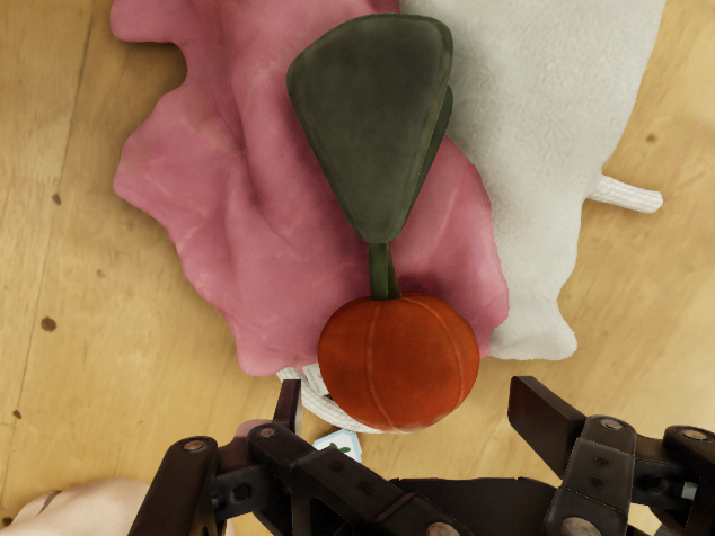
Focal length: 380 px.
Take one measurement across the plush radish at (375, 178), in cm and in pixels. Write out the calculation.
Real size ≈ 17.0 cm
Endpoints: (362, 15), (397, 433)
Size in the image = √((397 - 362)² + (433 - 15)²) = 419 px
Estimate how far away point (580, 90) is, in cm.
15.2
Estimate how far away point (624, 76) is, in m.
0.150
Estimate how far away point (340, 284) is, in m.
0.203
